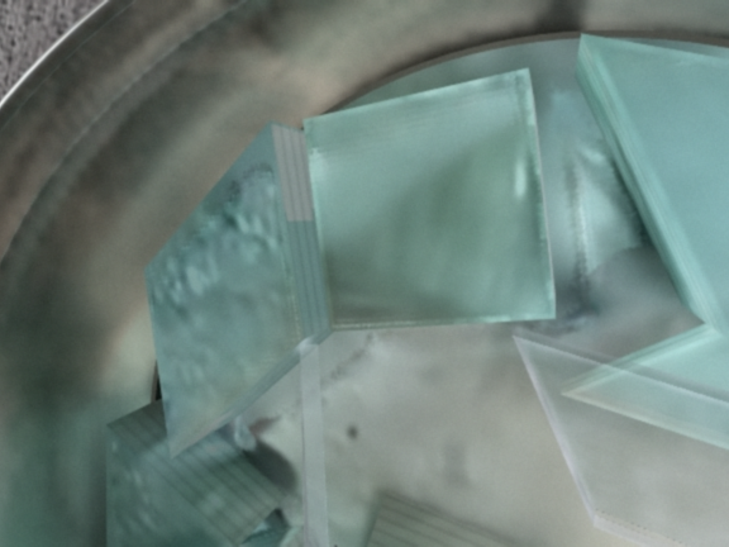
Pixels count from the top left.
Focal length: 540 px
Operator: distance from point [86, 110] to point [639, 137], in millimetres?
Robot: 100 millimetres
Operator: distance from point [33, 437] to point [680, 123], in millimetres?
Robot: 170 millimetres
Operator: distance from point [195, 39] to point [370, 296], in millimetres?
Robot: 63 millimetres
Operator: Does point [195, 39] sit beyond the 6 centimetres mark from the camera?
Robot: yes
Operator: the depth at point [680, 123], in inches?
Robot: 3.9 inches
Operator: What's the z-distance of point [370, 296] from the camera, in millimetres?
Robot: 124 millimetres
